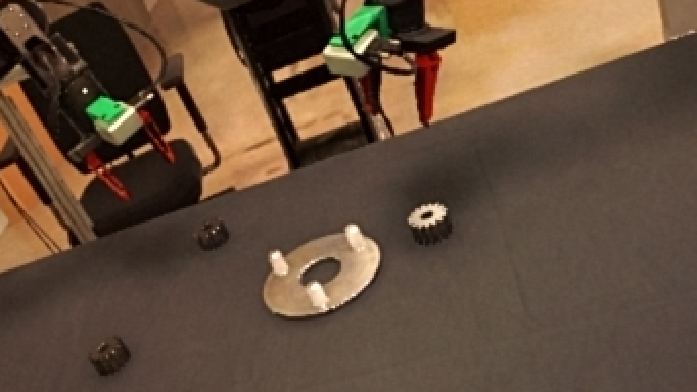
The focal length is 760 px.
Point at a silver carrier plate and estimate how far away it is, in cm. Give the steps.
Position in the image: (287, 305)
Edge pixels: (264, 295), (381, 256)
Span in the image = sqrt((381 - 264)^2 + (295 - 256)^2) = 123 px
Real span: about 13.7 cm
Distance = focal length * real span / span in the image = 760 * 13.7 / 123 = 84.7 cm
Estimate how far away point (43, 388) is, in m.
0.90
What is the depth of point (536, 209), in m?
0.77
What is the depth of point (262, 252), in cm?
93.5
